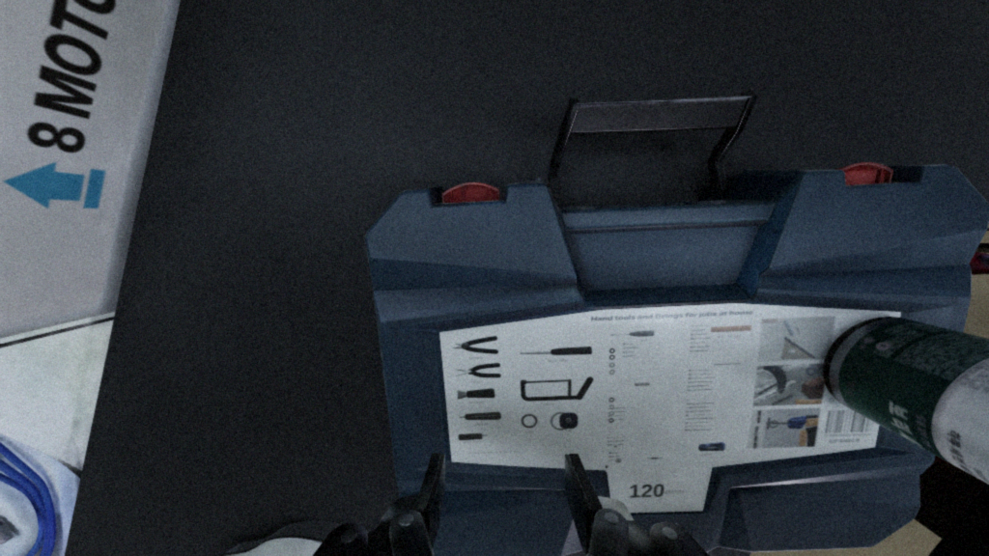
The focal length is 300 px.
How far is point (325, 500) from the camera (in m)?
0.32
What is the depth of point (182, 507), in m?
0.32
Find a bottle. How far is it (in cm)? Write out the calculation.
Location: (931, 409)
Opposite edges: (898, 435), (955, 331)
Size in the image = √((955 − 898)² + (435 − 331)²) = 119 px
Physical size ≈ 6.0 cm
Distance = focal length × physical size / size in the image = 300 × 6.0 / 119 = 15.1 cm
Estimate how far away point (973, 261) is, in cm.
33.2
